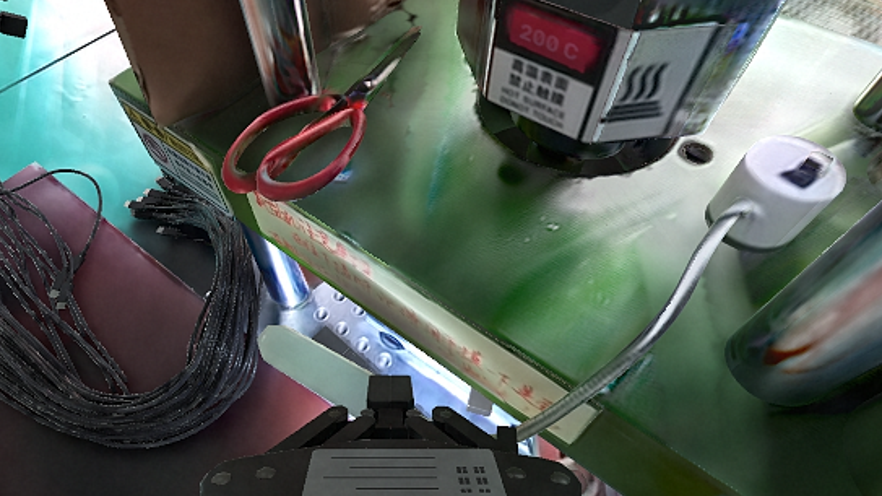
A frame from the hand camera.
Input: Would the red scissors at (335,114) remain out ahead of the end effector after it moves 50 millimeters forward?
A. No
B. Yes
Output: B
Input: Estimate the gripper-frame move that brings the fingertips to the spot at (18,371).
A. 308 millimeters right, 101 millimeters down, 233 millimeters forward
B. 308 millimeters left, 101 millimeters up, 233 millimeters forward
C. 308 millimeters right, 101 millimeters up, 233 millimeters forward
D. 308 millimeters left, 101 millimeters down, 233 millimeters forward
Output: D
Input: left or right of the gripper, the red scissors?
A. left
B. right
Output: A
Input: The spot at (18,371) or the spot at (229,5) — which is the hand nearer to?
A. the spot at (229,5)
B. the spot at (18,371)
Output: A
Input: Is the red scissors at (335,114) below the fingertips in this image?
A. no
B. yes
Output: A
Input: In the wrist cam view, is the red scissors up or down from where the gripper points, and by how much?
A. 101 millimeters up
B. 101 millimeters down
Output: A
